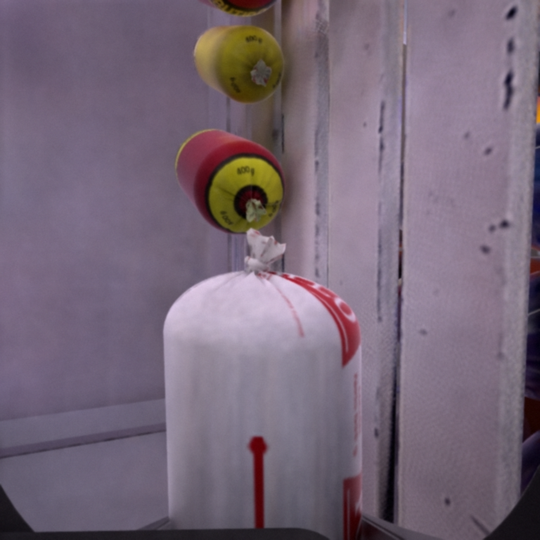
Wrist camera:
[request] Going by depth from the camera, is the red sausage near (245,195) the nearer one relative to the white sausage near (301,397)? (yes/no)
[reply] no
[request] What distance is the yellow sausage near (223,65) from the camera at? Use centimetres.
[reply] 25.5cm
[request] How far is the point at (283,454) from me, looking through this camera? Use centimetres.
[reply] 10.1cm
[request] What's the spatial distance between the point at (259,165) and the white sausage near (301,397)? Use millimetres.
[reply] 179mm
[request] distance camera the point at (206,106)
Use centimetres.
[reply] 51.5cm
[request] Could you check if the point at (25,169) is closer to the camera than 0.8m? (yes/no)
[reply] yes
